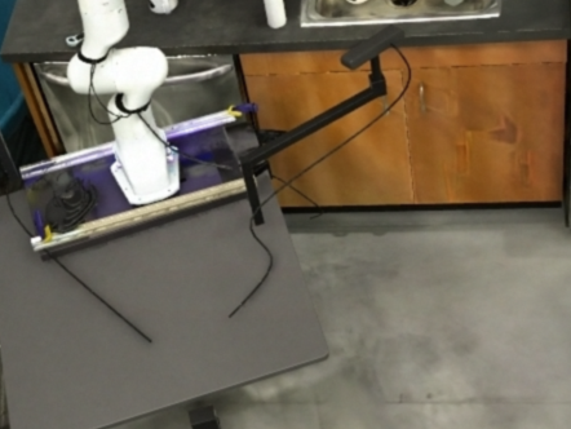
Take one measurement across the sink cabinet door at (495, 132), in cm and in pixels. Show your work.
Real size: about 45.3 cm
Endpoints: (408, 135), (564, 131)
Apparent size = sqrt((564 - 408)^2 + (135 - 131)^2) = 156 px
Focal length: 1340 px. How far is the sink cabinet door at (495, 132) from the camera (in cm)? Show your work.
Depth = focal length * real size / apparent size = 1340 * 45.3 / 156 = 389.1 cm
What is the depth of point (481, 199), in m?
4.176
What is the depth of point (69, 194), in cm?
350.4
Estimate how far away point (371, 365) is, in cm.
401.0
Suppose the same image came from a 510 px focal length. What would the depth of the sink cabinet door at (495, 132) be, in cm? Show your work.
Depth = focal length * real size / apparent size = 510 * 45.3 / 156 = 148.1 cm
